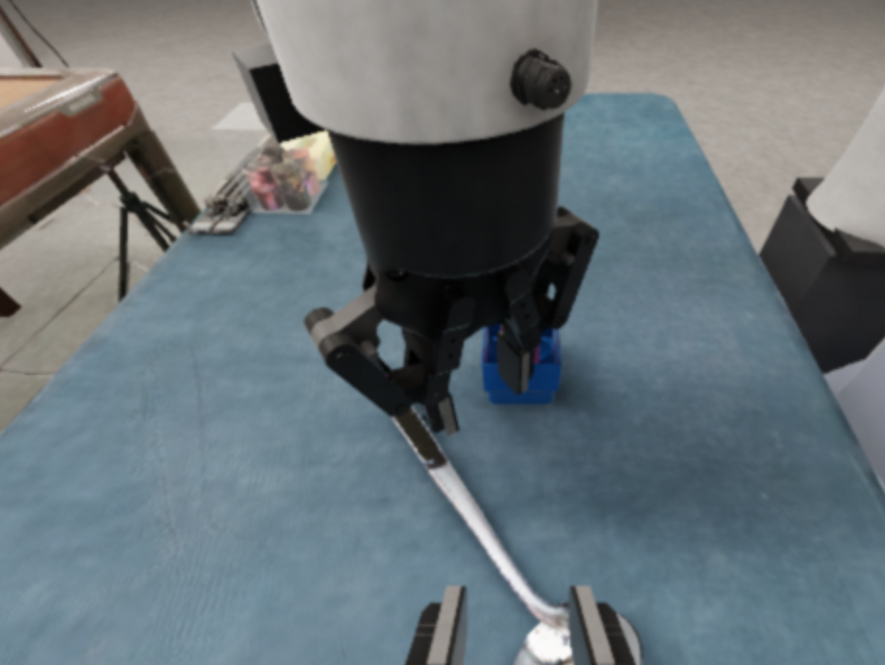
> what's the forward distance to pixel <599, 561> from the fingertips along the gripper's pointing direction
Measure in mm.
147 mm
> Pixel <240, 646> — how much sideways and how much up or down to line up (mm)?
left: 168 mm, down: 100 mm
> What's the camera depth reading for pixel <240, 646> (mm)?
274 mm
> Horizontal alignment with pixel <599, 561> requires moving which way, left or right?
right
